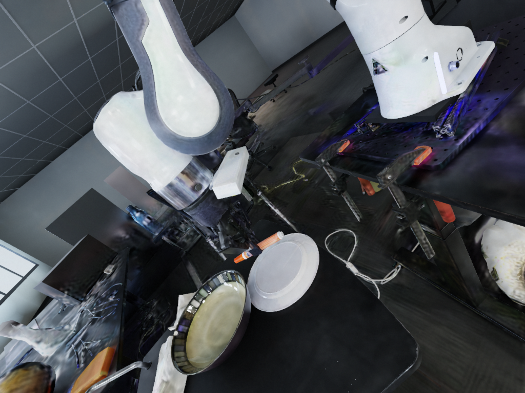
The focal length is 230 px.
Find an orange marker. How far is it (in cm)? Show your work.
Pixel: (263, 243)
Edge pixels: (259, 247), (283, 233)
Size in the image = sqrt((283 - 259)^2 + (247 - 233)^2) = 28 px
Real size ≈ 5.7 cm
Distance from the camera = focal length * real size / size in the image = 230 * 5.7 / 28 = 46.8 cm
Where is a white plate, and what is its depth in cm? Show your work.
Pixel: (296, 257)
Edge pixels: (252, 303), (314, 241)
Size in the image = sqrt((314 - 252)^2 + (303 - 241)^2) = 88 px
Real size ≈ 18.7 cm
Distance from the camera = focal length * real size / size in the image = 230 * 18.7 / 88 = 48.9 cm
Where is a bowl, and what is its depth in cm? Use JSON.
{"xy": [227, 305], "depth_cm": 52.7}
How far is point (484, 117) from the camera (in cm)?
38.6
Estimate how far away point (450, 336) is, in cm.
80.8
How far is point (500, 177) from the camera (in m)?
0.316
